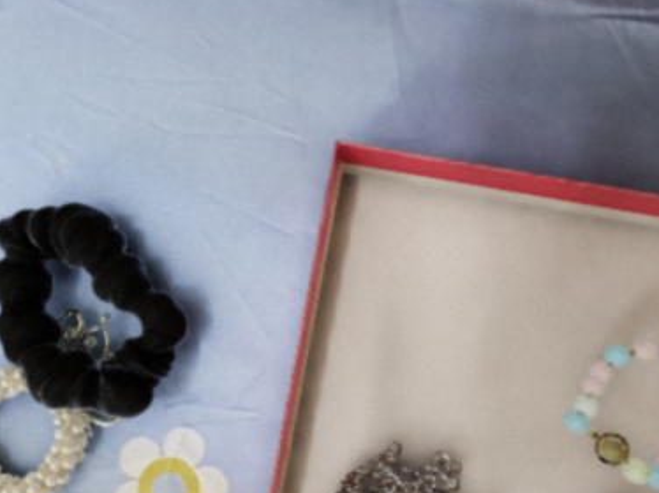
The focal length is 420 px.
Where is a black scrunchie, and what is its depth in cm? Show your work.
Location: (59, 372)
Opposite edges: (3, 218), (149, 407)
Apparent size = sqrt((149 - 3)**2 + (407 - 218)**2) = 239 px
Actual size ~ 9.2 cm
Distance = focal length * actual size / apparent size = 420 * 9.2 / 239 = 16.2 cm
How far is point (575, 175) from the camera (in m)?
0.177
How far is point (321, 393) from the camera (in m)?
0.174
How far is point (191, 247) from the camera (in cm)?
18.0
